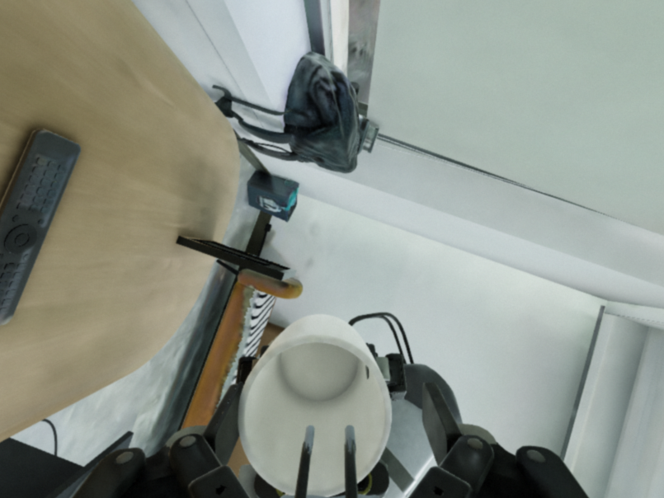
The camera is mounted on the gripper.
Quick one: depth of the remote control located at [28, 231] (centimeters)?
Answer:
Maybe 30.6cm.
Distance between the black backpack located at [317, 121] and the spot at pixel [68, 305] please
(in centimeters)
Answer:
They're about 76.9cm apart.
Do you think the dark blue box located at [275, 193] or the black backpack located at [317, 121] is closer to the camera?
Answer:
The black backpack, by the look of it.
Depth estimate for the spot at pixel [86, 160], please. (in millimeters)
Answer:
Close to 348mm.
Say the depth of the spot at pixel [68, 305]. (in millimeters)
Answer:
Looks like 404mm.
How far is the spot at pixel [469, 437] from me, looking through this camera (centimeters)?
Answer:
I'd estimate 12.1cm.
